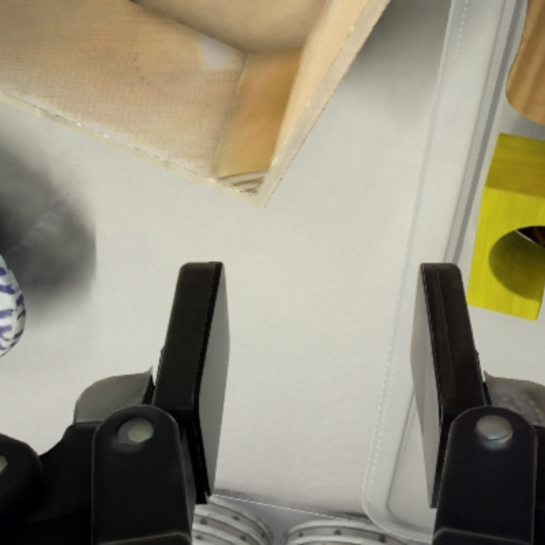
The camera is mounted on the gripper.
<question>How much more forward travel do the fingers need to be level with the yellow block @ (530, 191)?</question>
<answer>13.1cm</answer>
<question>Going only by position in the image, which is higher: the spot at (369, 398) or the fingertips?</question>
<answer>the fingertips</answer>
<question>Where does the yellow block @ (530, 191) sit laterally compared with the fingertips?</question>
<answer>6.8cm right</answer>
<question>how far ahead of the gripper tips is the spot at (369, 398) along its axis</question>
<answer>21.8cm</answer>
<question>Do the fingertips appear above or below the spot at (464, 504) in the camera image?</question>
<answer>above</answer>
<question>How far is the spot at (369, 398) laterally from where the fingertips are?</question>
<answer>2.4cm right</answer>
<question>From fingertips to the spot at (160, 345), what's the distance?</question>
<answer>31.6cm</answer>
